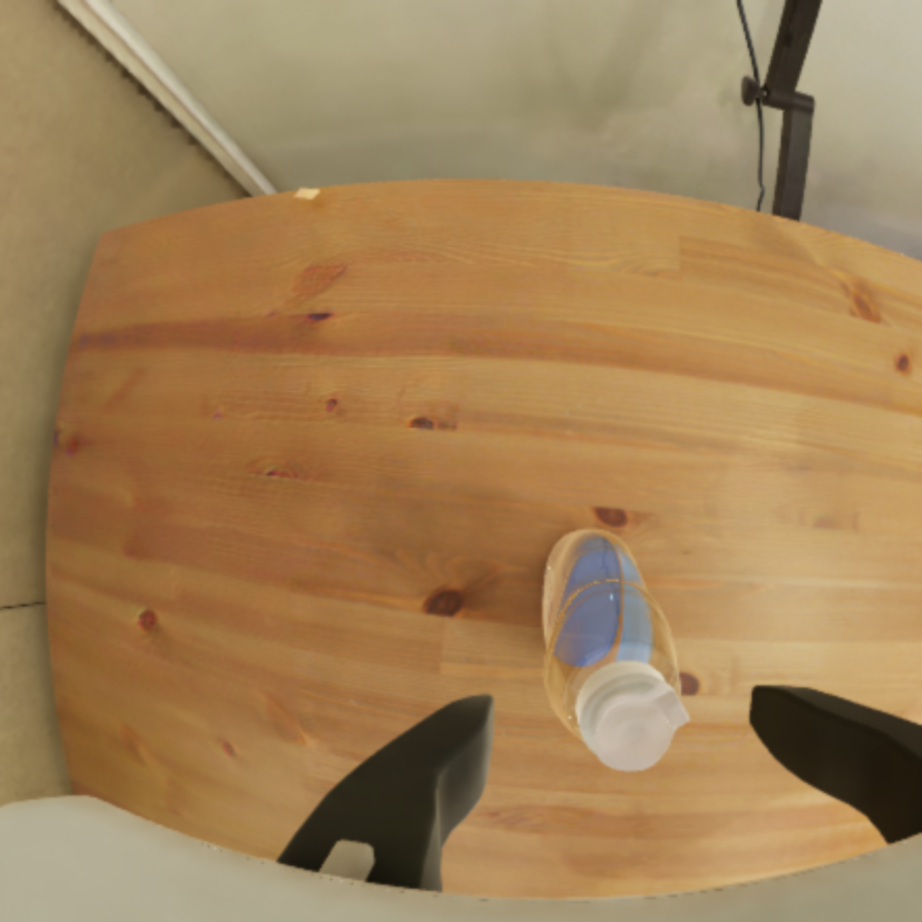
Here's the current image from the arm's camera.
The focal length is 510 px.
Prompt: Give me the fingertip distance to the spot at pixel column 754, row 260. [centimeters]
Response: 38.6 cm.

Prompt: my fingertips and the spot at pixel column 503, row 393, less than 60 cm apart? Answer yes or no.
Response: Yes.

